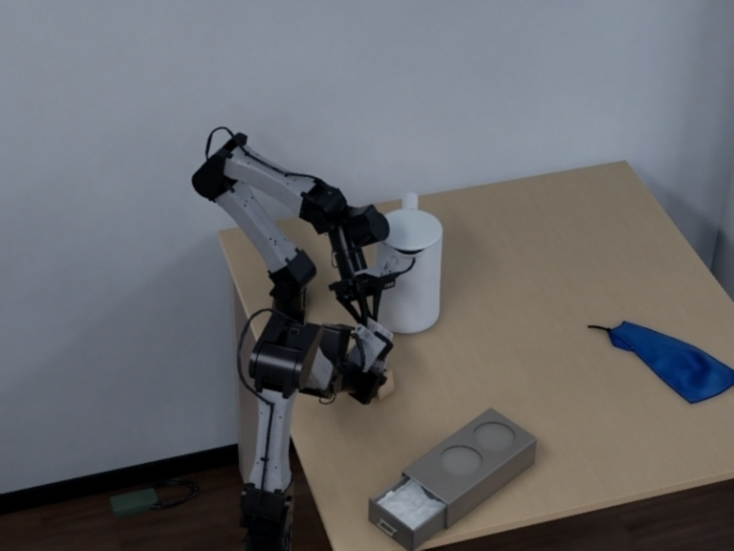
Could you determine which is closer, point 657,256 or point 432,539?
point 432,539

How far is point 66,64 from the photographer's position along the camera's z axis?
320.5cm

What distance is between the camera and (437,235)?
317.5 centimetres

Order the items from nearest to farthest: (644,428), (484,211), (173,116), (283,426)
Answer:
1. (283,426)
2. (644,428)
3. (173,116)
4. (484,211)

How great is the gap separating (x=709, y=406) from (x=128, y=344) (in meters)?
1.370

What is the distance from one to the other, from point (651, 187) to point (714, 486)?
77.6 centimetres

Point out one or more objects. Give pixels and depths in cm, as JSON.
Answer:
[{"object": "blue cloth", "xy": [676, 356], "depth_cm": 322.7}, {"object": "grey box", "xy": [486, 436], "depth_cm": 295.5}]

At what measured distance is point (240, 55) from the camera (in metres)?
3.321

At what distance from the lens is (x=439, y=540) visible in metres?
2.847

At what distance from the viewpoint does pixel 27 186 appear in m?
3.349

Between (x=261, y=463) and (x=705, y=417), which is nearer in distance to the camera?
(x=261, y=463)

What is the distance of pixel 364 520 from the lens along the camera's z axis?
287.5 cm

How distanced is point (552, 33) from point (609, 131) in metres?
0.344

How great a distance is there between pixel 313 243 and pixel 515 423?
705 millimetres

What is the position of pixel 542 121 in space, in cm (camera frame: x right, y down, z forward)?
(41.1, -36.1, 368.6)

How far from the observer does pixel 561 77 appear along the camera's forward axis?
11.895ft

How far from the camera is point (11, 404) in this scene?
3.696 m

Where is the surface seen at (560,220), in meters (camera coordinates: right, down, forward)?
(0.443, -0.126, 3.604)
